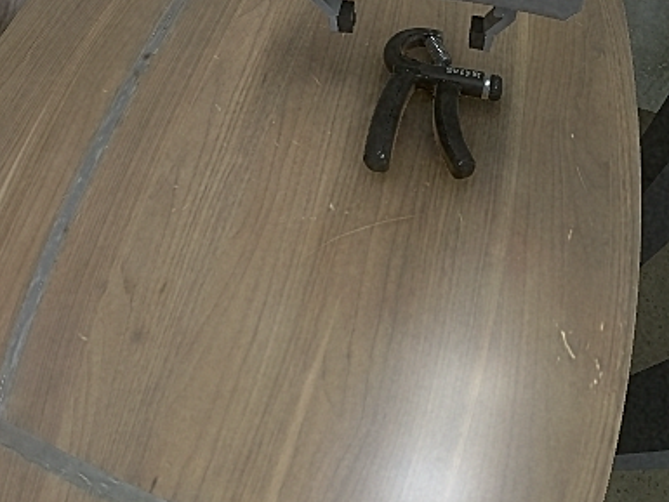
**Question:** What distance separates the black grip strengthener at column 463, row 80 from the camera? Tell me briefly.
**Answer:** Looks like 39 centimetres.

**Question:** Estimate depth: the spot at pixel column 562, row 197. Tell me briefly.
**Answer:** Looks like 37 centimetres.

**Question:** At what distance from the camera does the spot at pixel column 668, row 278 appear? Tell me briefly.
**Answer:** I'd estimate 121 centimetres.

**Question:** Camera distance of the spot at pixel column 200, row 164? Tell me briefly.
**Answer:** I'd estimate 41 centimetres.

